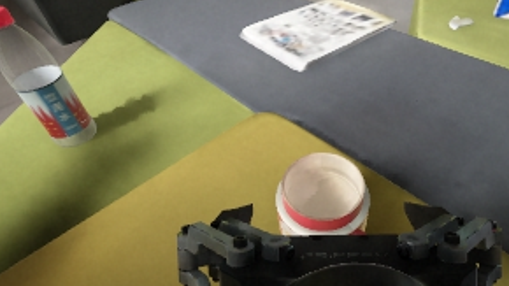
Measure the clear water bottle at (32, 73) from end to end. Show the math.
Actual size ≈ 20.0 cm
Edge pixels: (1, 26), (80, 144)
Size in the image = √((80 − 1)² + (144 − 26)²) = 142 px
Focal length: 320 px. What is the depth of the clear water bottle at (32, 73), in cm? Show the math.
Distance from the camera = focal length × actual size ÷ size in the image = 320 × 20.0 ÷ 142 = 45.1 cm
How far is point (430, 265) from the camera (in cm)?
11.1
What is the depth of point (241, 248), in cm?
11.4
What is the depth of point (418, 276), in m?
0.10
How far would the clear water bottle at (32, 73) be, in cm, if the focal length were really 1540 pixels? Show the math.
Distance from the camera = focal length × actual size ÷ size in the image = 1540 × 20.0 ÷ 142 = 216.9 cm
